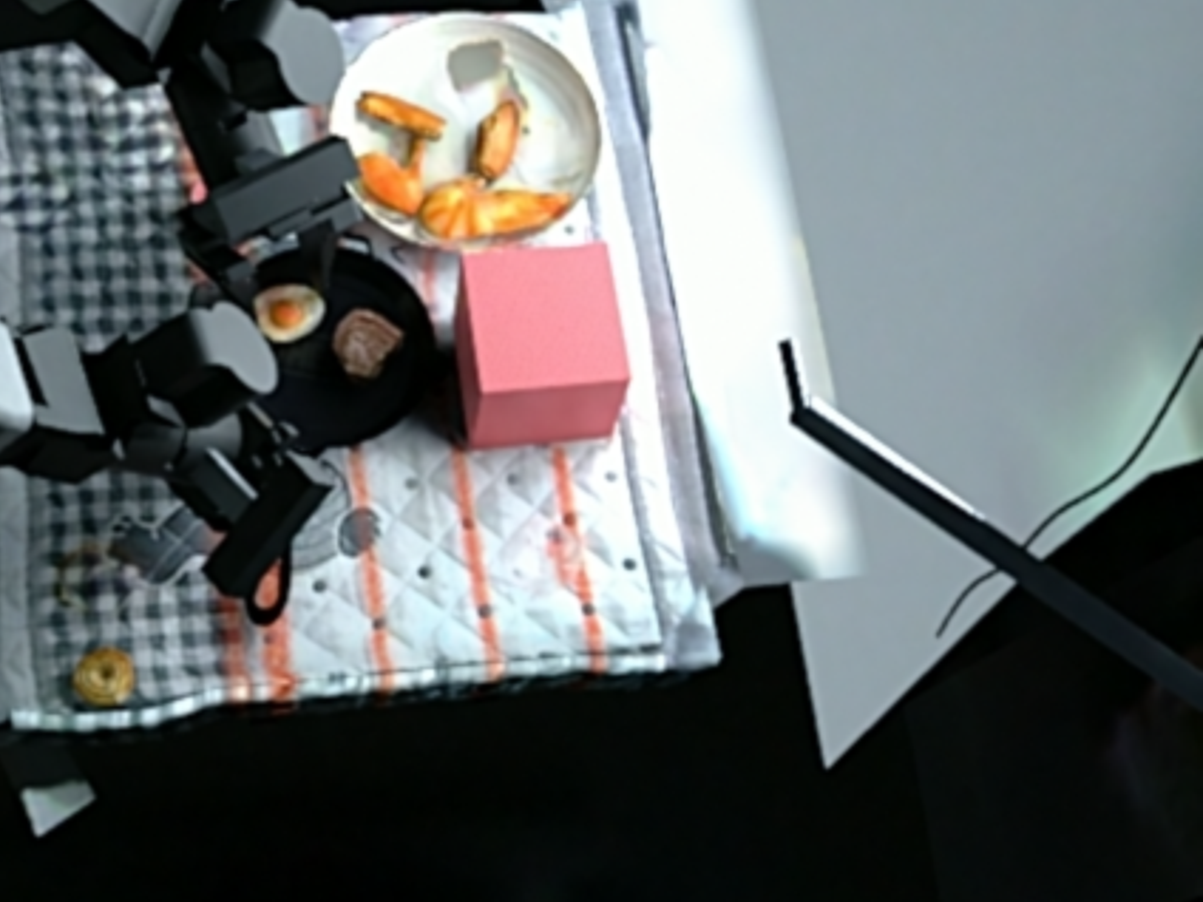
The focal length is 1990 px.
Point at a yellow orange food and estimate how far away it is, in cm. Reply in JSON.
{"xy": [455, 199], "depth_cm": 139.0}
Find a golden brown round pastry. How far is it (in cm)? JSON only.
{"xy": [112, 665], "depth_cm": 126.9}
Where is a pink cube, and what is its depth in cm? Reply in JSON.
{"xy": [549, 387], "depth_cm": 126.6}
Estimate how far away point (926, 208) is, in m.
1.193
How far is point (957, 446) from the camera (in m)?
1.176
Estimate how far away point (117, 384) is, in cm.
110.6
